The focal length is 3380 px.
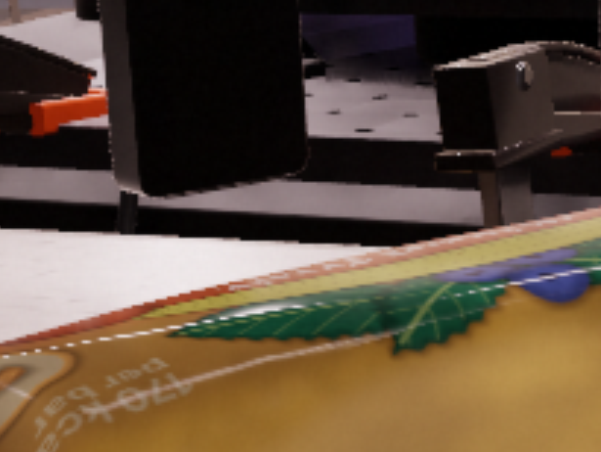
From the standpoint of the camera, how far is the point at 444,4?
991mm

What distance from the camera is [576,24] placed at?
3.240 feet

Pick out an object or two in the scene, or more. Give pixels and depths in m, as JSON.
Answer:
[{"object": "mixed fruit snack bar", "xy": [435, 391], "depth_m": 0.307}]

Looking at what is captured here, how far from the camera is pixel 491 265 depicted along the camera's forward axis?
0.321m

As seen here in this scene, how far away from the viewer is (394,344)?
30.4cm

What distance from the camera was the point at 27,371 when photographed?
0.989ft

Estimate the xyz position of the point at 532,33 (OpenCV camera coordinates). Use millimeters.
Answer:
(68, -56, 995)

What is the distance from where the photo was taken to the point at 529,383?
0.313 m

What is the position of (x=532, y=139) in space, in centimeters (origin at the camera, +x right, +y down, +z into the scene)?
(5.6, -2.1, 81.3)

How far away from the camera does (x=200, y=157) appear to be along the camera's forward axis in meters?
0.368

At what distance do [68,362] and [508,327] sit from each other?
0.041m

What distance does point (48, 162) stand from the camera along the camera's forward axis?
0.961 meters
